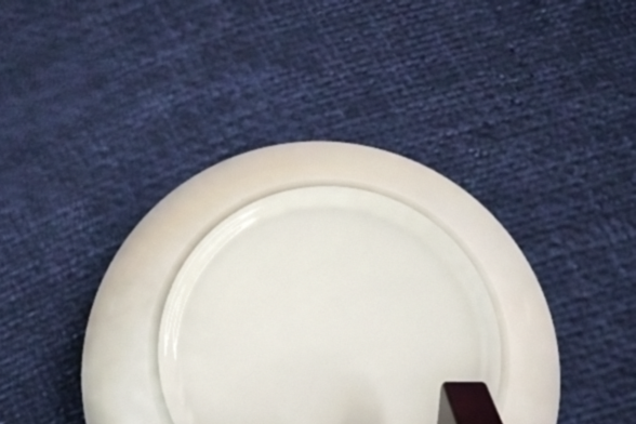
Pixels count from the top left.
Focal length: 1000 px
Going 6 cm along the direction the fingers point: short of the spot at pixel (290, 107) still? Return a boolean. true
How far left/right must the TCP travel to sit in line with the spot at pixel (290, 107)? Something like 29 mm to the right.
